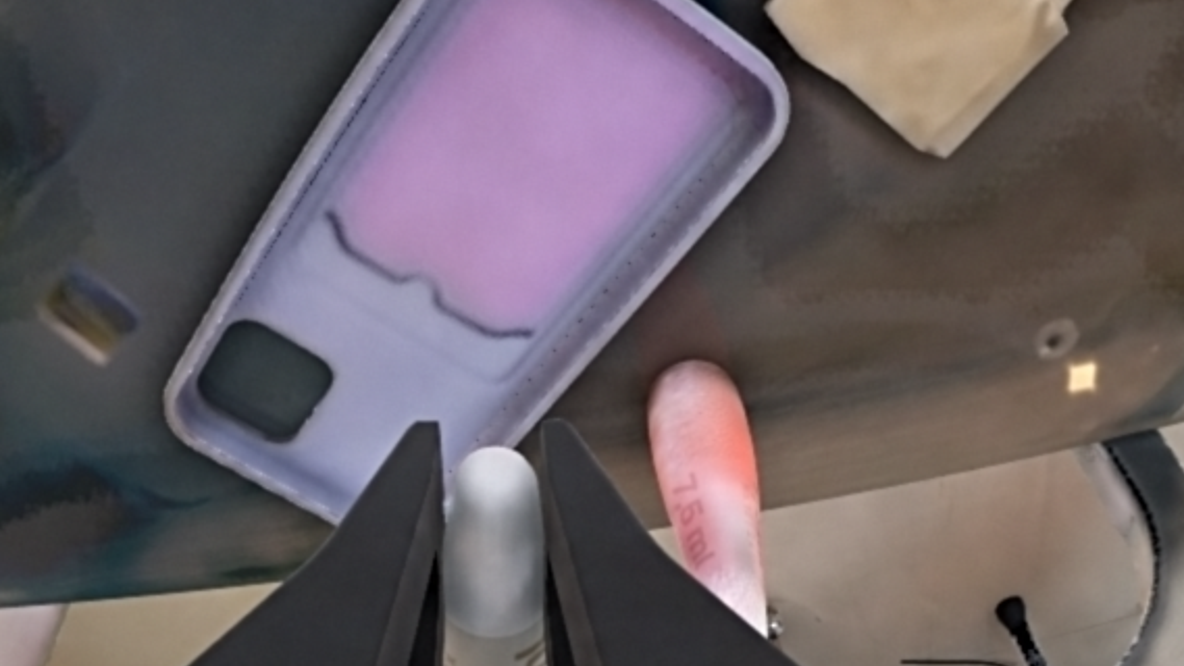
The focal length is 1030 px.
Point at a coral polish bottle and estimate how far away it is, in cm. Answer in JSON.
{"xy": [693, 442], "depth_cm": 21.5}
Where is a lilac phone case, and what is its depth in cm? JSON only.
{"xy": [554, 59], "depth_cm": 20.2}
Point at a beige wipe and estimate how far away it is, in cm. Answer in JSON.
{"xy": [883, 1], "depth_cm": 18.8}
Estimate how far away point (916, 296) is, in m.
0.232
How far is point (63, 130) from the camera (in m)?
0.213
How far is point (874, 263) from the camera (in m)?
0.228
